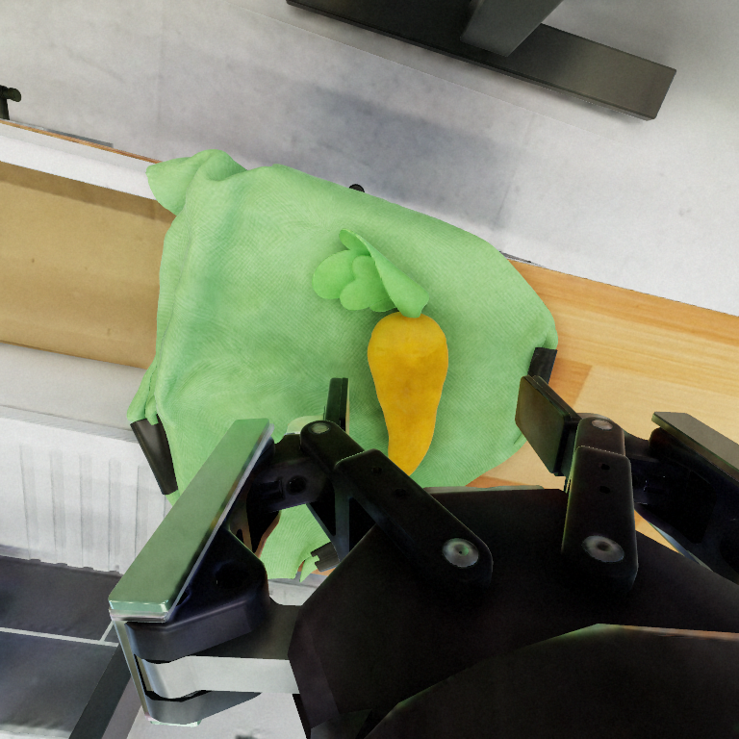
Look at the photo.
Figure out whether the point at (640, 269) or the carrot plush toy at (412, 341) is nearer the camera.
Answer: carrot plush toy at (412, 341)
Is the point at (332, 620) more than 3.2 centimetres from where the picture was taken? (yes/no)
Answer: Yes
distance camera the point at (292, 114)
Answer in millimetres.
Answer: 686
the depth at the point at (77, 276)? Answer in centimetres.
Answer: 31.0
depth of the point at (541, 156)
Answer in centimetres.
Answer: 71.7
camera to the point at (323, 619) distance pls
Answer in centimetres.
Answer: 6.7
